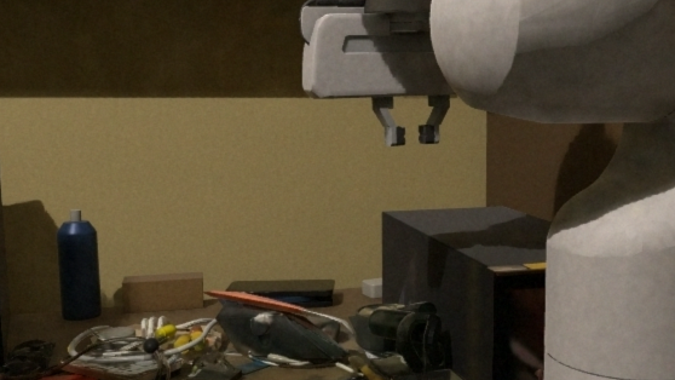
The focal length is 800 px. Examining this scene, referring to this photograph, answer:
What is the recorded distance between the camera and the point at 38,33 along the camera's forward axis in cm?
125.2

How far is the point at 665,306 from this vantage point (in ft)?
1.331

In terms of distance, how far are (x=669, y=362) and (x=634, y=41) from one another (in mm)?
171

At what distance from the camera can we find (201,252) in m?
1.334

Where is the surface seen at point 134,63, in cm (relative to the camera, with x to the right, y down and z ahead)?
(-30.6, -19.3, 128.3)

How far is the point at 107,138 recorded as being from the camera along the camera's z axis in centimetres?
128.7

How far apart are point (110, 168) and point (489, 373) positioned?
0.754m

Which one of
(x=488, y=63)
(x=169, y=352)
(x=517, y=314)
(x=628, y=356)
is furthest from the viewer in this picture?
(x=169, y=352)

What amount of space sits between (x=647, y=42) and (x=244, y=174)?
1.002 metres

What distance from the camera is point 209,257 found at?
4.389 feet

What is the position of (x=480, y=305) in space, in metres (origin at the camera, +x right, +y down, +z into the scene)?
(0.141, 0.114, 0.778)

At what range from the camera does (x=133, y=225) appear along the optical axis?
1.309m

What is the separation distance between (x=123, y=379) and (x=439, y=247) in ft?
1.176

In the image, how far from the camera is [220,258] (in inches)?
52.81

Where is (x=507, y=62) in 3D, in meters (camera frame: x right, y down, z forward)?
(0.082, -0.062, 0.381)

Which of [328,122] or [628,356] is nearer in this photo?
[628,356]

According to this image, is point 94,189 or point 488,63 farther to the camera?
point 94,189

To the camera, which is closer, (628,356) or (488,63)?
(488,63)

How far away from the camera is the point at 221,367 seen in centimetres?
89.5

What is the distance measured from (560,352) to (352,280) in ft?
3.120

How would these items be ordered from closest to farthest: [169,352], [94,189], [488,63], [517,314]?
[488,63], [517,314], [169,352], [94,189]

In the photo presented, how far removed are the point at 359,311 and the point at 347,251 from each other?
386mm

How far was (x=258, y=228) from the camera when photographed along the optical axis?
1348 mm
